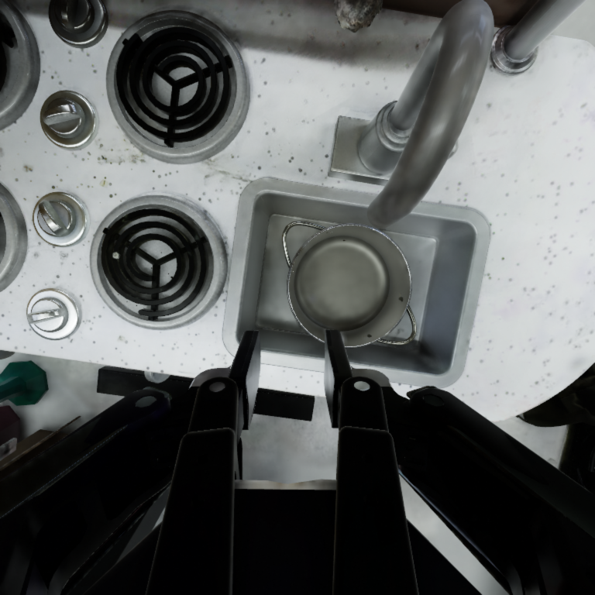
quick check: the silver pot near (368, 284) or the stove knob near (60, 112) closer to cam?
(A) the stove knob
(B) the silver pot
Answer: A
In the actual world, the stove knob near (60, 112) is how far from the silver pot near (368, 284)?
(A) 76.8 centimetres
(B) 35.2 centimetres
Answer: B
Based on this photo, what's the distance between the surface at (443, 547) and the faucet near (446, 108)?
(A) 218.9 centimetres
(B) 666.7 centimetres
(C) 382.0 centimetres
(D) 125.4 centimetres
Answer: D
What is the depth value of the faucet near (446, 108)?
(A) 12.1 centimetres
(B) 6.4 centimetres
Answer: A
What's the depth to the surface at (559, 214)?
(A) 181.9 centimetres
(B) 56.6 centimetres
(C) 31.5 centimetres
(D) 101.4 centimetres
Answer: C
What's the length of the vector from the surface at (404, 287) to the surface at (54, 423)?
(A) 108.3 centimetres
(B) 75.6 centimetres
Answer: A
